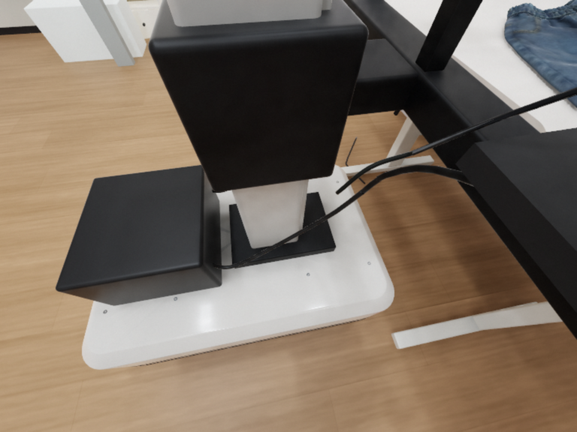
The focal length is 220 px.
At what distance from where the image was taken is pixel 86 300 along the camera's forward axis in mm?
903

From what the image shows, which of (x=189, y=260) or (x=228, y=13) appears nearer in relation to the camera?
(x=228, y=13)

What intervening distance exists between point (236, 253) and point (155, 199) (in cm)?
21.4

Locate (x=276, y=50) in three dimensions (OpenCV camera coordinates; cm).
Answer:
(-0.9, -13.2, 17.7)

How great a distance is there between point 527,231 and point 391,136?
1.514 meters

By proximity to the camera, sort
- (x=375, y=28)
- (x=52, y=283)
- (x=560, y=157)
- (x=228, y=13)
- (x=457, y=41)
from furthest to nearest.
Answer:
1. (x=52, y=283)
2. (x=375, y=28)
3. (x=457, y=41)
4. (x=228, y=13)
5. (x=560, y=157)

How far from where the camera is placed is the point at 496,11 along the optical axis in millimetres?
605

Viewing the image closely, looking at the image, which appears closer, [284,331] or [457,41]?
[457,41]

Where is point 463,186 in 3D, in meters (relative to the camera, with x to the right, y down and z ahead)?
(0.174, -0.029, 0.219)

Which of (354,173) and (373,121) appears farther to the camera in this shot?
(373,121)

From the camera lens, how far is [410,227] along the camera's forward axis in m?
1.090

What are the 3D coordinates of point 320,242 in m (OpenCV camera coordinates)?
(0.082, 0.068, 0.566)

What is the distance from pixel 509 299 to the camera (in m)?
0.917

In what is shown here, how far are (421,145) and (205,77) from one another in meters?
1.555

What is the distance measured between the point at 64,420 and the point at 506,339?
1.564m

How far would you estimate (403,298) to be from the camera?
0.915 meters

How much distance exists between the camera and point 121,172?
4.138 feet

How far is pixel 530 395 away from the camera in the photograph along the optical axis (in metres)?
0.754

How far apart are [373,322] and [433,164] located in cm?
99.8

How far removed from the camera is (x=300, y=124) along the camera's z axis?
0.239m

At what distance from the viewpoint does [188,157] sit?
1.327 m

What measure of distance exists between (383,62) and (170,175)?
46.7cm

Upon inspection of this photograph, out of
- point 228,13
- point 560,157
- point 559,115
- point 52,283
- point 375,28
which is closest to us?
point 560,157
